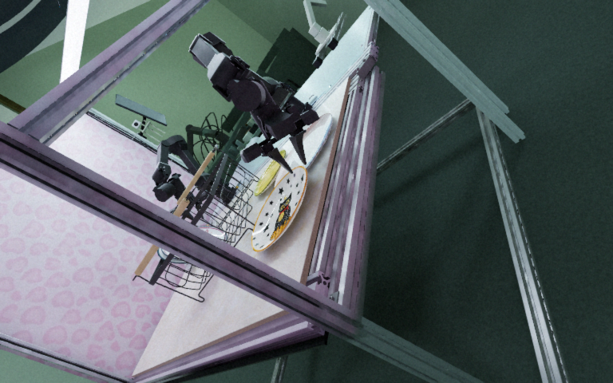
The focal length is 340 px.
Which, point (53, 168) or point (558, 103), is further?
point (558, 103)

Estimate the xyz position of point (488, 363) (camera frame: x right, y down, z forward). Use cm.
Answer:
(53.2, 50.2, 97.8)

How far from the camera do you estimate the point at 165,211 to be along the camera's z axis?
14.67 inches

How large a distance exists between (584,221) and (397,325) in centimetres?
73.1

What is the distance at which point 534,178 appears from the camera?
1188 mm

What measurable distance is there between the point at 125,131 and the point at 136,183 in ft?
1.018

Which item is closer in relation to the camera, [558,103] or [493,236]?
[493,236]

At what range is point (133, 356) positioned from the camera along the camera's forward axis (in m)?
1.332

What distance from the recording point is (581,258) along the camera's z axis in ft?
3.038

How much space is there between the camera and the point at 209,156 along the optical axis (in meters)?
1.219

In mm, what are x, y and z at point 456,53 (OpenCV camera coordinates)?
(974, -901, 2182)

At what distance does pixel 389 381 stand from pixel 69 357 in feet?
3.838

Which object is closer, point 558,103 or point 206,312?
point 206,312

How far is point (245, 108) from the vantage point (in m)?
0.626

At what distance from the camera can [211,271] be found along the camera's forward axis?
39.5cm

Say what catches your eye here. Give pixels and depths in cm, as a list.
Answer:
- black wire dish rack [181,203]: 80.4 cm
- white plate [270,213]: 82.0 cm

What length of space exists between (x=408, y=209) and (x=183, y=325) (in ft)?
3.833

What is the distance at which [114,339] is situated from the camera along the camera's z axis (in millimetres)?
1324
